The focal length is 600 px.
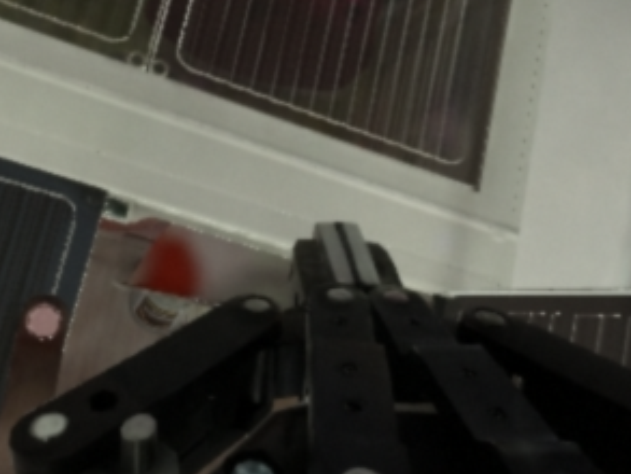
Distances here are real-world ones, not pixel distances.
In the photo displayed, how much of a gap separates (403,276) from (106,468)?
25.4 centimetres

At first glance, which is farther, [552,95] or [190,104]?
[552,95]

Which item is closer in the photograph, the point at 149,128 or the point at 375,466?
the point at 375,466

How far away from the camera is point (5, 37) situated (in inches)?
9.73

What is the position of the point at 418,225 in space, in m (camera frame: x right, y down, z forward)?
(0.052, -0.007, 0.335)

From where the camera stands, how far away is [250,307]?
11.8cm

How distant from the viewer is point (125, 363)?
98mm

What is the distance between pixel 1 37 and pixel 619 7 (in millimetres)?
894

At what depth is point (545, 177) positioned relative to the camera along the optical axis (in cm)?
82.6

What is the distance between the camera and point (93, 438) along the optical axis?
0.271 ft

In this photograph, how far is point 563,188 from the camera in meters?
0.837

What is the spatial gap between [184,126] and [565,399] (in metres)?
0.214

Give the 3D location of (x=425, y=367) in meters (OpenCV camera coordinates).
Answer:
(0.017, 0.021, 0.103)

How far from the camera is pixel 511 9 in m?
0.378

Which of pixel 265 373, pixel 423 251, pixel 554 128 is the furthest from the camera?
pixel 554 128

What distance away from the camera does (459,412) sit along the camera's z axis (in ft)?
0.307

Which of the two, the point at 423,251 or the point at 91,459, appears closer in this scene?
the point at 91,459

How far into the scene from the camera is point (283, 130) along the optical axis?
12.00 inches

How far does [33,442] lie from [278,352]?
0.168 feet

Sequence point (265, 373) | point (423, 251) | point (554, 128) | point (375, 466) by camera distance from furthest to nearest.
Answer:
point (554, 128)
point (423, 251)
point (265, 373)
point (375, 466)

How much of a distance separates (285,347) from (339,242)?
1.69 inches

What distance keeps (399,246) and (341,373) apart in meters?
0.235

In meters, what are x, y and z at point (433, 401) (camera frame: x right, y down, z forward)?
(0.018, 0.026, 0.100)
